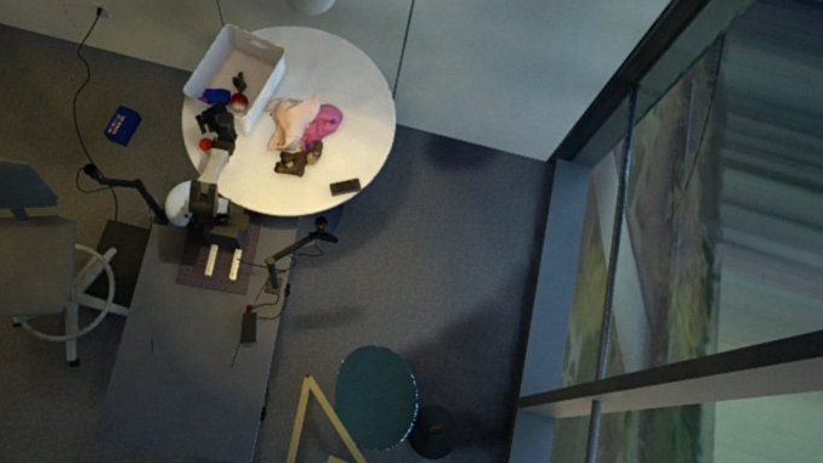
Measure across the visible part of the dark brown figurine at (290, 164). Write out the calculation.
True size ≈ 20.9 cm
Edges: (274, 170), (321, 154)
Size in the image = √((321 - 274)² + (170 - 154)²) = 50 px
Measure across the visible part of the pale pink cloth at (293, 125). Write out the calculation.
True size ≈ 22.2 cm
Edges: (292, 98), (295, 149)
Size in the image = √((295 - 292)² + (149 - 98)²) = 51 px
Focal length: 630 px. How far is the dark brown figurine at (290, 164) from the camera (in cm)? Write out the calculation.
Distance from the camera = focal length · true size / size in the image = 630 · 20.9 / 50 = 263.3 cm
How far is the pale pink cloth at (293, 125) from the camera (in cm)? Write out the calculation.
Distance from the camera = focal length · true size / size in the image = 630 · 22.2 / 51 = 274.2 cm
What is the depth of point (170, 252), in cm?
271.9
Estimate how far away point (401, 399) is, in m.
2.941
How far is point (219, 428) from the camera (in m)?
2.502
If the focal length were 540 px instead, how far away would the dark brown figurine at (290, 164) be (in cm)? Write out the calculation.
Distance from the camera = focal length · true size / size in the image = 540 · 20.9 / 50 = 225.7 cm
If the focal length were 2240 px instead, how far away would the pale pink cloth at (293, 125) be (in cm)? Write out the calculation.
Distance from the camera = focal length · true size / size in the image = 2240 · 22.2 / 51 = 975.1 cm
